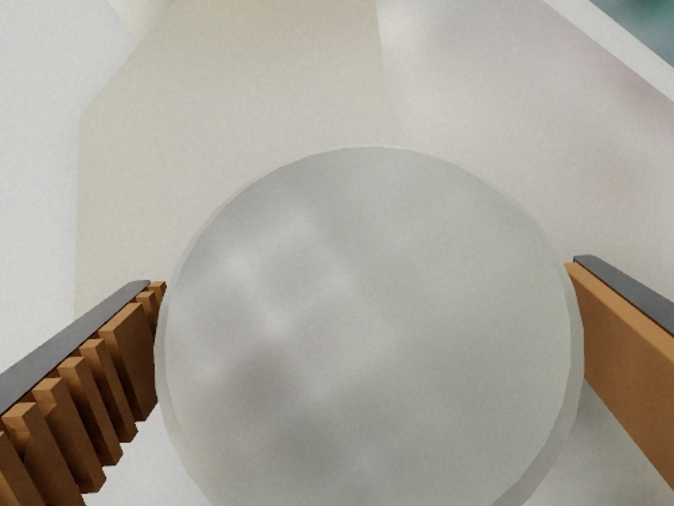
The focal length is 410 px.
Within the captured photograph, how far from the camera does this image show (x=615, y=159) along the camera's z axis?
0.105 m

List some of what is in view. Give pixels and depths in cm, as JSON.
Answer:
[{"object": "small jar", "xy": [424, 403], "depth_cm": 4.9}]

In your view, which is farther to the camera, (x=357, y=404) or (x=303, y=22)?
(x=303, y=22)

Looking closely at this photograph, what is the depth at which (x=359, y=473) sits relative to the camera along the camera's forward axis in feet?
0.153

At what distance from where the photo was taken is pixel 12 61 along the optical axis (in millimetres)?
144

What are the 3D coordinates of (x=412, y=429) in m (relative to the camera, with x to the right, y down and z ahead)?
(0.009, 0.022, 0.048)

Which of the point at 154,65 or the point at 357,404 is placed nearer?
the point at 357,404

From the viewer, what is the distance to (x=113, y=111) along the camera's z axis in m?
0.123

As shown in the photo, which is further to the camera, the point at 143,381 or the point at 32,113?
the point at 32,113

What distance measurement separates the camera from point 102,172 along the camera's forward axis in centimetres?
11.5

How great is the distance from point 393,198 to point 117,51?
126 mm

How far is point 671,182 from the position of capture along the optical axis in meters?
0.101

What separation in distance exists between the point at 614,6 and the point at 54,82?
181 millimetres

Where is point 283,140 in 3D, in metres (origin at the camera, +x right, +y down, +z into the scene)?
(-0.014, -0.030, 0.113)

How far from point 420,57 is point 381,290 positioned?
9.9 centimetres

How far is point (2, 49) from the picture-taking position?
147 mm

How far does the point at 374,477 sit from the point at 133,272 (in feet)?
0.264

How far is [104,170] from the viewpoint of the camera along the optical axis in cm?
11.6
